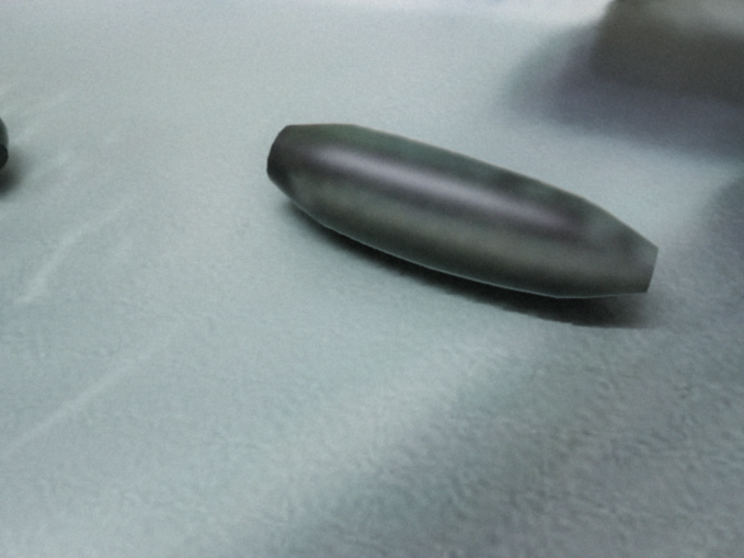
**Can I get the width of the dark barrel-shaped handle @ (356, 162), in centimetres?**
Roughly 3.1 cm

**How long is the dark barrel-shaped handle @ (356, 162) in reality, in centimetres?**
Roughly 10.2 cm

